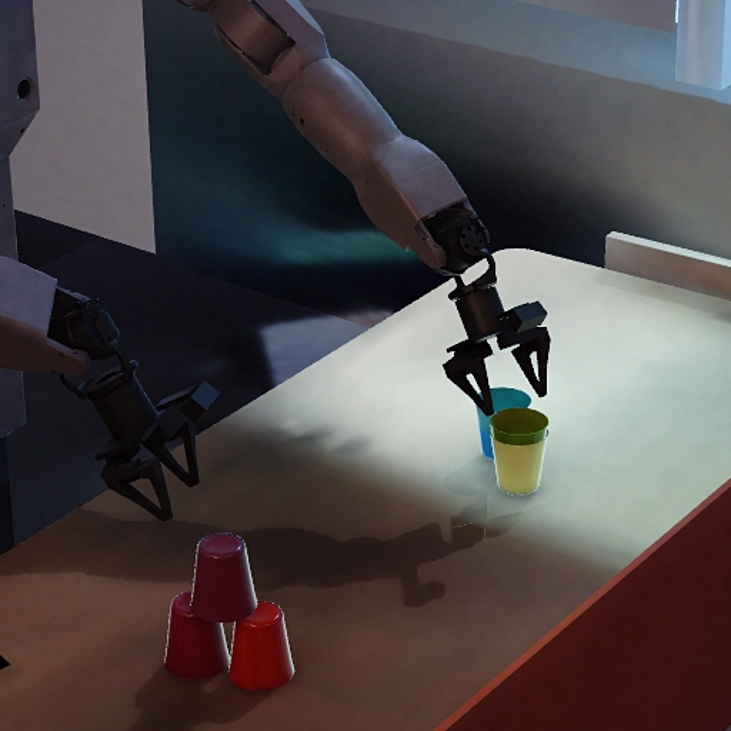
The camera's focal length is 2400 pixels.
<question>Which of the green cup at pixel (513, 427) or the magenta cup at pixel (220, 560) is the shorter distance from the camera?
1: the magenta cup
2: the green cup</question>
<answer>1</answer>
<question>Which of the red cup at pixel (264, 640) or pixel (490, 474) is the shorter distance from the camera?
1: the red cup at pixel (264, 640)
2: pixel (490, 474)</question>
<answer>1</answer>
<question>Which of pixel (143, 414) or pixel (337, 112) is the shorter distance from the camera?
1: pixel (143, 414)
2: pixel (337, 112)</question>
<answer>1</answer>
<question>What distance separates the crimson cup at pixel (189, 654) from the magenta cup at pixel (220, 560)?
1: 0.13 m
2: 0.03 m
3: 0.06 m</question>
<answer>1</answer>
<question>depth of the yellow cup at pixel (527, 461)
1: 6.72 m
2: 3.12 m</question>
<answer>2</answer>
